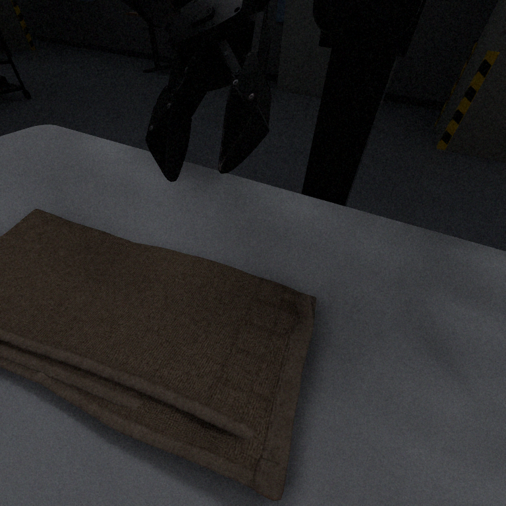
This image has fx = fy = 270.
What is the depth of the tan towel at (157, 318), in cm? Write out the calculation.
Actual size ~ 17.9 cm
Edge pixels: (118, 431), (180, 252)
Size in the image = sqrt((180 - 118)**2 + (431 - 252)**2) = 189 px
Distance from the camera = focal length * actual size / size in the image = 270 * 17.9 / 189 = 25.6 cm
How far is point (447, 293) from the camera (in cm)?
32.7
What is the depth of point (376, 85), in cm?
64.5
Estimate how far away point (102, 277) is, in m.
0.289
